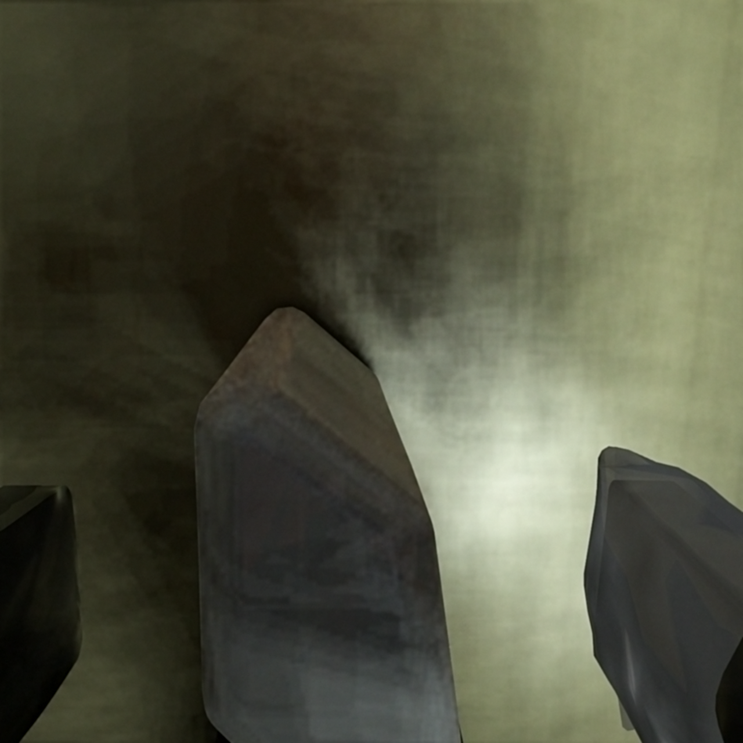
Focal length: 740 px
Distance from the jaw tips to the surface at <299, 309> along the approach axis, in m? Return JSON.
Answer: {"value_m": 0.061}
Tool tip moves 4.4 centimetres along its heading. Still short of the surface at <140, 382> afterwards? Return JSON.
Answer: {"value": true}
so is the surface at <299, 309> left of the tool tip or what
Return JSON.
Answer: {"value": true}
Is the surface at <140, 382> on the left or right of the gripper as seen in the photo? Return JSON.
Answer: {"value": "left"}
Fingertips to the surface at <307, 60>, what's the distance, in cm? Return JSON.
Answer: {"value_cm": 9.3}
